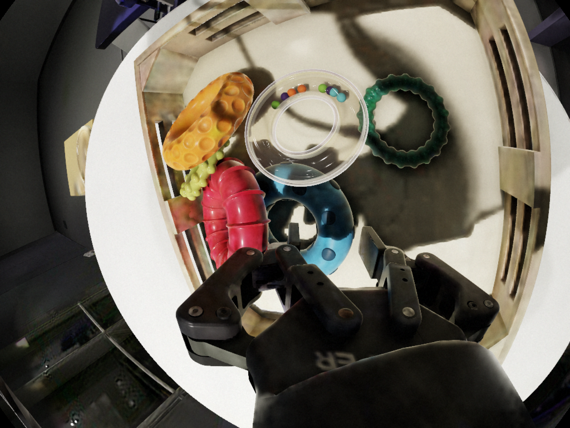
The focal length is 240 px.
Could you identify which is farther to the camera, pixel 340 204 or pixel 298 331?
pixel 340 204

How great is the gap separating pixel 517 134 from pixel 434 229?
0.093 metres

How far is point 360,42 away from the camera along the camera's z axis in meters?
0.132

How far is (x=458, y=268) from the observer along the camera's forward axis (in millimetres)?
151

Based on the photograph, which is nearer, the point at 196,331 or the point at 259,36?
the point at 196,331

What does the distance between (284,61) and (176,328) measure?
1.442 ft

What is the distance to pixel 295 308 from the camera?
85 mm

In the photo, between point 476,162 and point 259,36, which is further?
point 259,36

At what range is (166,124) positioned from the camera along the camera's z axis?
189mm

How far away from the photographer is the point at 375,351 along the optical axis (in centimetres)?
6.4

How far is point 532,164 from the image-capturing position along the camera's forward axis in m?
0.074

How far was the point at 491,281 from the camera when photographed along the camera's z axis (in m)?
0.140

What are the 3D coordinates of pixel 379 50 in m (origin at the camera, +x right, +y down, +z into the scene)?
(0.066, -0.114, 0.129)

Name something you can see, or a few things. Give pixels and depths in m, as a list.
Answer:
- orange ring (188, 134): 0.131 m
- clear ring (266, 121): 0.149 m
- green ring (386, 86): 0.128 m

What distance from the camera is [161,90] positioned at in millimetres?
179

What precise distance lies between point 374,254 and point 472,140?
0.352ft

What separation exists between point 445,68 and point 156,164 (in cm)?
23.6

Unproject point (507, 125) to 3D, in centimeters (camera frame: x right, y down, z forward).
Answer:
(14.7, -5.8, 10.0)
